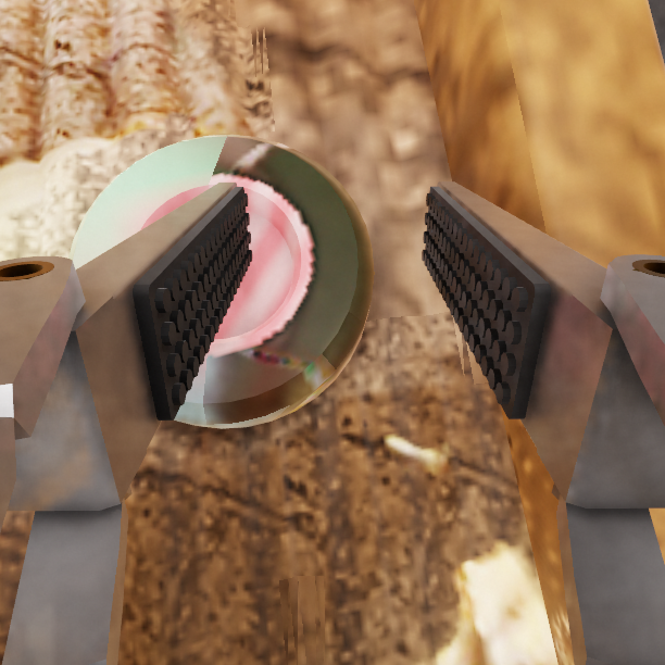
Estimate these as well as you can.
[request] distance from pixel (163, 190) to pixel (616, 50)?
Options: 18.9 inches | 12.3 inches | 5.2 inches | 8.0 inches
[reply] 5.2 inches
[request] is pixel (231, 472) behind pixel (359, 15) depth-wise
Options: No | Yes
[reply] No
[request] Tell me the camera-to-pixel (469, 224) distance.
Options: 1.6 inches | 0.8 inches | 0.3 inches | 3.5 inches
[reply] 3.5 inches
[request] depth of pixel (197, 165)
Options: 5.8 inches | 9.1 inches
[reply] 5.8 inches
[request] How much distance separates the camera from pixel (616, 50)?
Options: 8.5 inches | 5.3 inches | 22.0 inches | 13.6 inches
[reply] 5.3 inches
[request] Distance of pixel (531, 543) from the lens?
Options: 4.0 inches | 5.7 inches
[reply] 5.7 inches
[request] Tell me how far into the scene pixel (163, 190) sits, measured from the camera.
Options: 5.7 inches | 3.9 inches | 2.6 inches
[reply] 5.7 inches
